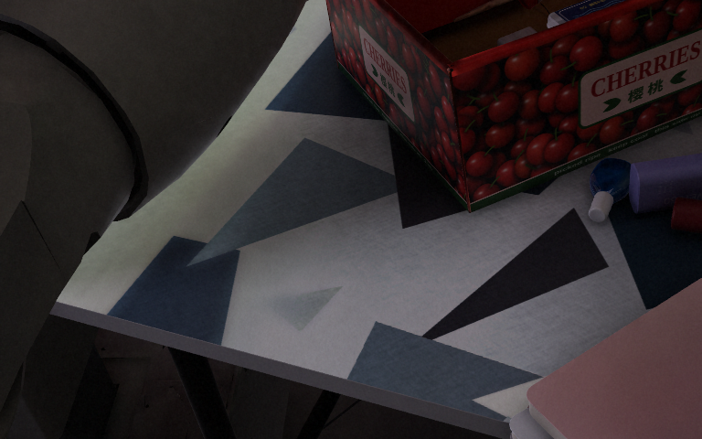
<question>Say the depth of the blue small bottle near (x=611, y=176).</question>
<answer>Approx. 27.1in.</answer>
<question>Say the depth of the surface at (x=694, y=25).</question>
<answer>Approx. 27.0in.</answer>
<question>Say the depth of the surface at (x=220, y=401).</question>
<answer>Approx. 32.7in.</answer>
<question>Say the depth of the surface at (x=260, y=28).</question>
<answer>Approx. 15.1in.</answer>
<question>Say the depth of the surface at (x=561, y=174).</question>
<answer>Approx. 28.3in.</answer>
<question>Say the depth of the surface at (x=377, y=92).</question>
<answer>Approx. 31.0in.</answer>
<question>What's the range from the camera to the surface at (x=408, y=80)?</question>
<answer>Approx. 27.8in.</answer>
<question>The surface at (x=148, y=79) — depth?</question>
<answer>Approx. 13.1in.</answer>
